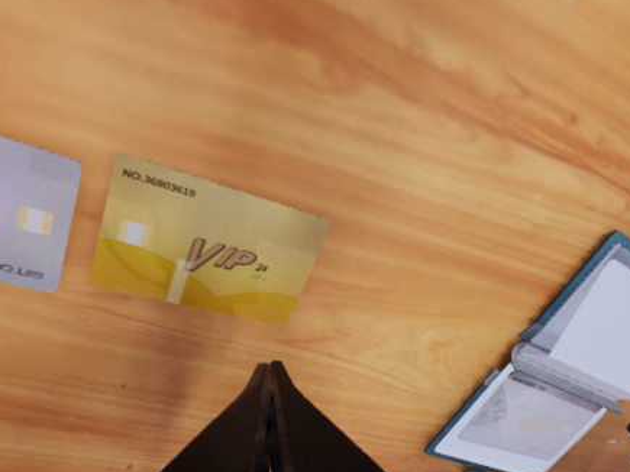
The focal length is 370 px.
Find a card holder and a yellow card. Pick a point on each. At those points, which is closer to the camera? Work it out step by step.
Card holder: at (616, 343), depth ≈ 19.6 cm
Yellow card: at (265, 270), depth ≈ 15.8 cm
Comparison: 15.8 < 19.6
Closer: yellow card
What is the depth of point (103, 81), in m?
0.122
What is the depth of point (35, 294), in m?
0.147
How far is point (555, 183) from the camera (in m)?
0.167
